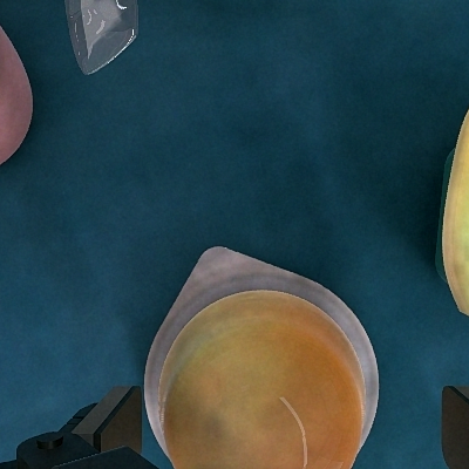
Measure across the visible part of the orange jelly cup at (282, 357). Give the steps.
Physical span ≈ 8.6 cm
Opposite edges: (147, 357), (374, 357)
Span in pixels = 374 − 147 = 227 px
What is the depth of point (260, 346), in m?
0.150
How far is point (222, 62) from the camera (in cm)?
19.6
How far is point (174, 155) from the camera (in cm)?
19.6
